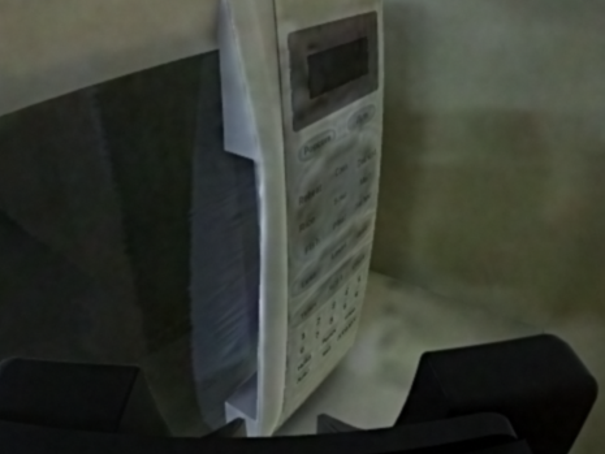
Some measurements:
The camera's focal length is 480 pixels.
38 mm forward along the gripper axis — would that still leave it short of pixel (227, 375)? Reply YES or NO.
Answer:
YES
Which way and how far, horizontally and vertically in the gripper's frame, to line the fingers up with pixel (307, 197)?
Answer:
Go 1.5 cm right and 4.4 cm up.
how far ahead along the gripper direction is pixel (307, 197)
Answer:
9.2 cm forward.
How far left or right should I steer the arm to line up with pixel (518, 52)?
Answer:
It's 18.0 cm right.
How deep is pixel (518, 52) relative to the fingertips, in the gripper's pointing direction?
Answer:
21.0 cm more.
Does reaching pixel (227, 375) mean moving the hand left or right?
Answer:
I'm going with left.
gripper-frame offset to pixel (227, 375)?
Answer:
Go 2.4 cm left, 3.5 cm down and 6.2 cm forward.
